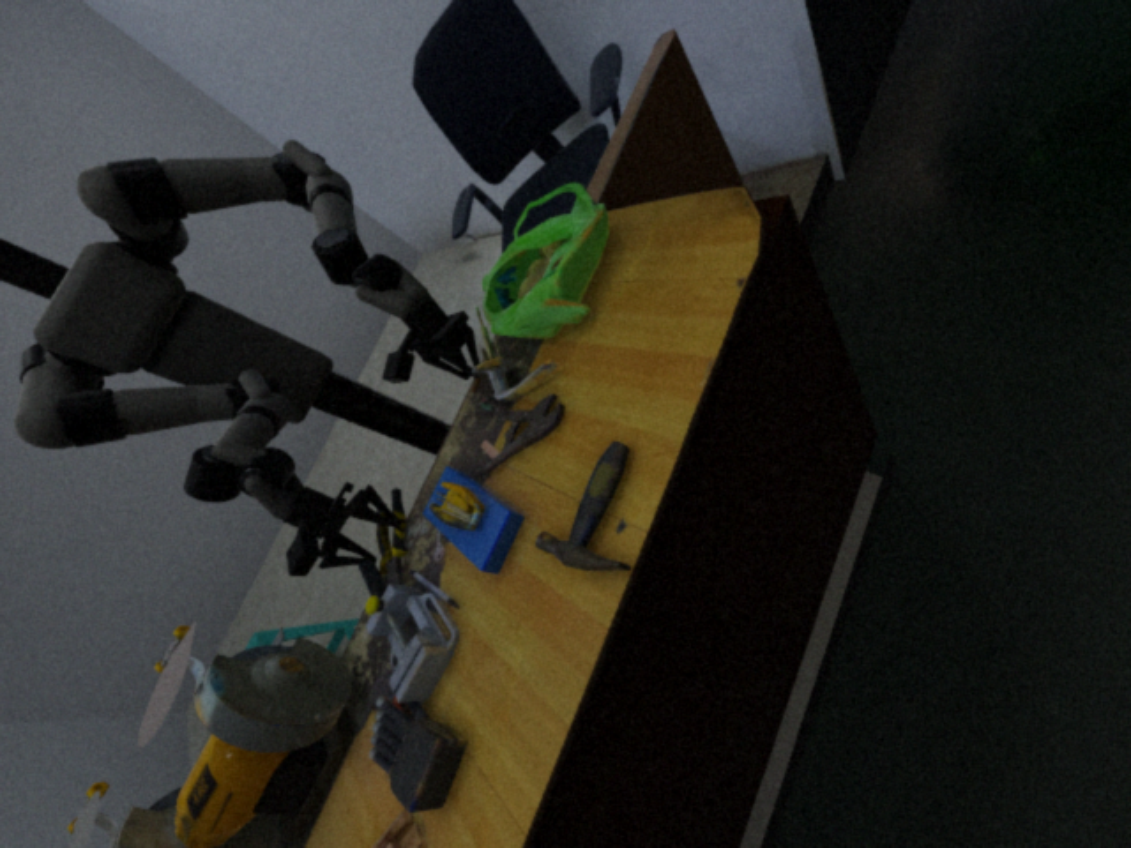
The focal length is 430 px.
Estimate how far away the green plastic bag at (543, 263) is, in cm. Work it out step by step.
Physical size ≈ 24.0 cm
Edge pixels: (525, 337), (563, 185)
Size in the image = √((563 - 525)² + (337 - 185)²) = 157 px
Depth = focal length × physical size / size in the image = 430 × 24.0 / 157 = 65.7 cm
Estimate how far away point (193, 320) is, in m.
0.81
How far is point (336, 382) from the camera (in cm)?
109.8
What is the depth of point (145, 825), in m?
0.53
